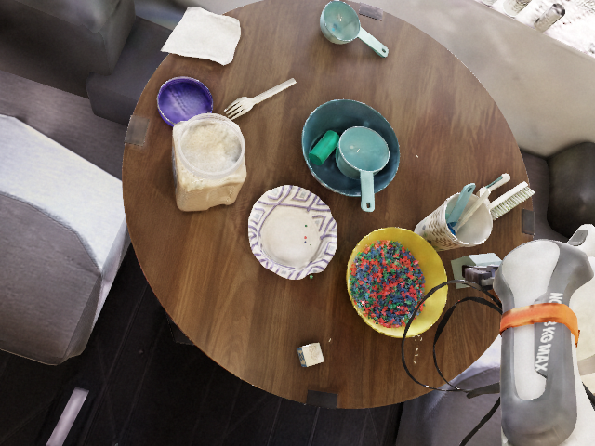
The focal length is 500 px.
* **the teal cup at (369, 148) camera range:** 35 inches
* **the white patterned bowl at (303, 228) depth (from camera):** 33 inches
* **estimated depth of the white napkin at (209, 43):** 35 inches
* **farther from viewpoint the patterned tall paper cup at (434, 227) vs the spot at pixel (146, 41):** the spot at pixel (146, 41)
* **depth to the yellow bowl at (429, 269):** 33 inches
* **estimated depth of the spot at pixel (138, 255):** 30 inches
